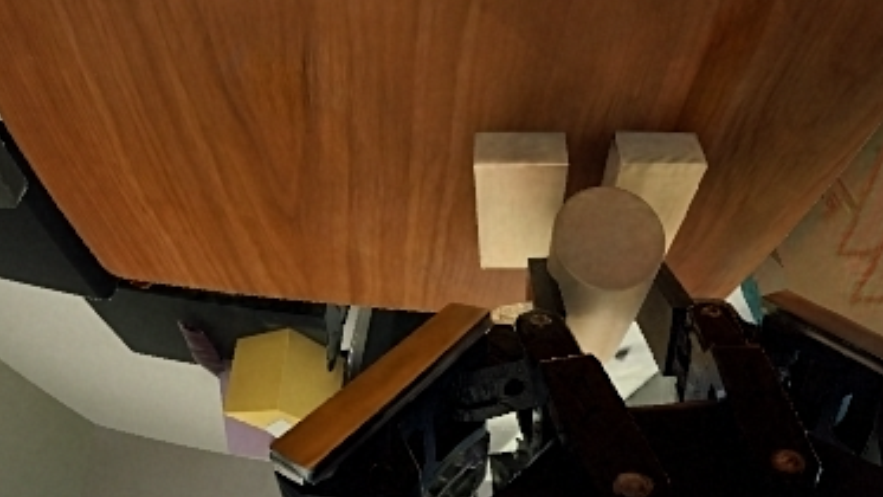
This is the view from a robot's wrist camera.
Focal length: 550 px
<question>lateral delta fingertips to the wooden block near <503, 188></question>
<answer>left 0.028 metres</answer>
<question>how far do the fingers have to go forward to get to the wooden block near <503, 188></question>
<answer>0.010 metres</answer>
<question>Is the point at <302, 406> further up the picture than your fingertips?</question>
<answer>no</answer>
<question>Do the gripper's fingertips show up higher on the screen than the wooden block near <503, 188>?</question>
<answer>no</answer>
